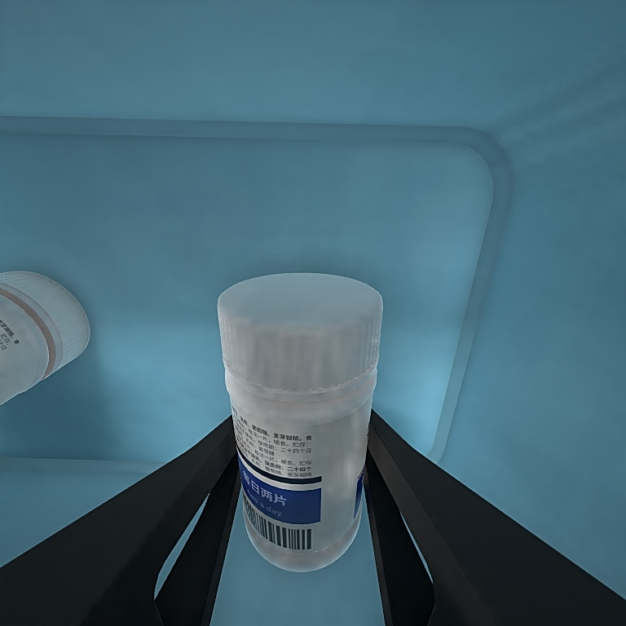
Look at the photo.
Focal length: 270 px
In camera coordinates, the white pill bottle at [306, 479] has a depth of 2.8 inches.
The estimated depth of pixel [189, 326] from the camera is 4.8 inches.
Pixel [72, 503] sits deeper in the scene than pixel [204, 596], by 2.5 inches.
